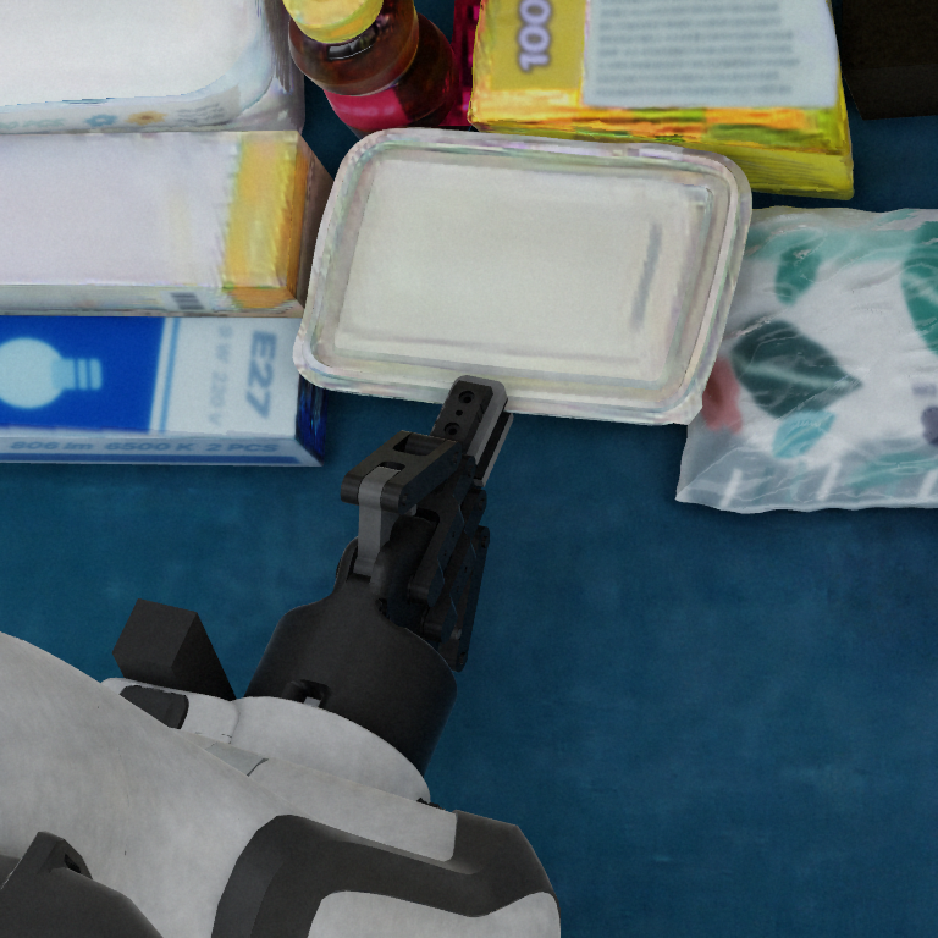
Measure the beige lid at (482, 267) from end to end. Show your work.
Physical size ≈ 17.8 cm
Endpoints: (315, 251), (733, 292)
Size in the image = √((733 - 315)² + (292 - 251)²) = 420 px
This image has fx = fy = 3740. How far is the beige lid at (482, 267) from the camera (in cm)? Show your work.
Distance from the camera = focal length · physical size / size in the image = 3740 · 17.8 / 420 = 158.5 cm
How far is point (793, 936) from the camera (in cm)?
146.0
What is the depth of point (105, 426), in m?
1.573
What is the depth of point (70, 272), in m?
1.570
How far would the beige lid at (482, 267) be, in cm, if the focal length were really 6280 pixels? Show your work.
Distance from the camera = focal length · physical size / size in the image = 6280 · 17.8 / 420 = 266.2 cm
